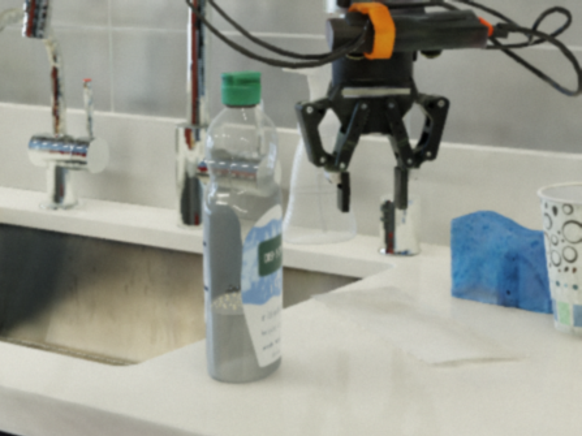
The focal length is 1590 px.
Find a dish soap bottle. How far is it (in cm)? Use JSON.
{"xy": [244, 255], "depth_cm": 115.8}
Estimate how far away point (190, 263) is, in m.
1.71
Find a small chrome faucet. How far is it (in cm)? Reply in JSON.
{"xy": [86, 160], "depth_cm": 180.6}
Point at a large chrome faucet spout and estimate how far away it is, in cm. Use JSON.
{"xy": [201, 43], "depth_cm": 168.3}
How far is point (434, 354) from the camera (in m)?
1.24
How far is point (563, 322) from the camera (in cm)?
129.4
